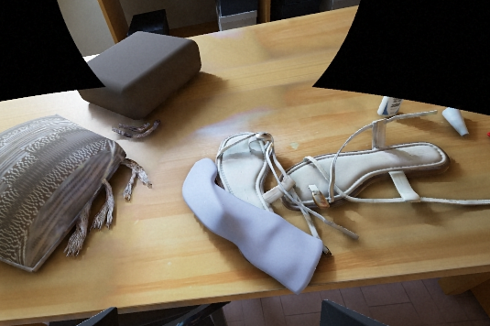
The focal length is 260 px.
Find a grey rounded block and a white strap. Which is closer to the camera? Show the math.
Grey rounded block: at (134, 62), depth ≈ 58.6 cm
White strap: at (470, 202), depth ≈ 35.1 cm
Depths: 35.1 < 58.6
Closer to the camera: white strap
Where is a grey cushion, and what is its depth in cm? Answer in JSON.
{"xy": [18, 185], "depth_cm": 40.2}
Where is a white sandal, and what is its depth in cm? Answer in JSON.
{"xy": [243, 168], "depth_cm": 43.9}
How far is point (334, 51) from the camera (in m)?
0.651
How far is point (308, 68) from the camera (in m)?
0.622
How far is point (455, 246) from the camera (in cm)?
32.4
